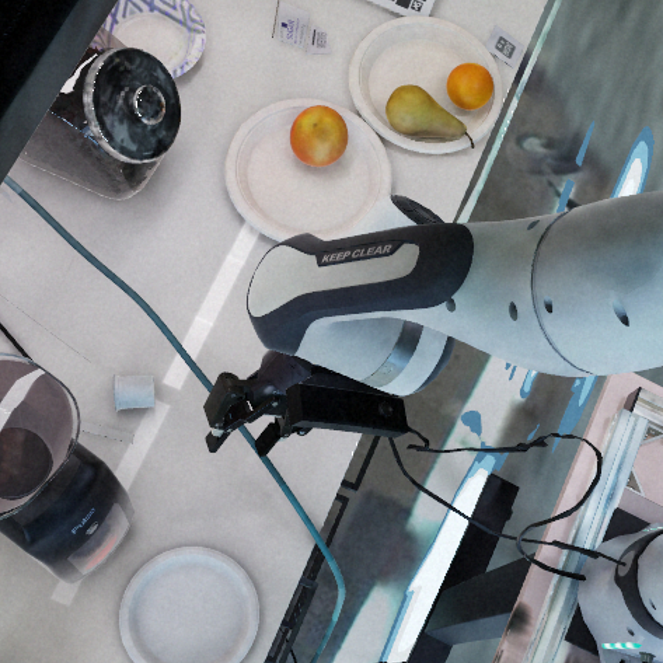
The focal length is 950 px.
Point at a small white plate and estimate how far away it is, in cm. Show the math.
Location: (201, 614)
Opposite edges: (119, 616), (258, 616)
Span in the image = 258 - 119 = 139 px
Actual span ≈ 15.7 cm
Depth = focal length × actual span / span in the image = 950 × 15.7 / 139 = 107.3 cm
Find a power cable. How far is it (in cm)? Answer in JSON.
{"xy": [335, 573], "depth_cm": 117.4}
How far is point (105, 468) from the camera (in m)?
0.941
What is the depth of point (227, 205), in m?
1.253
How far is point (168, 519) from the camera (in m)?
1.127
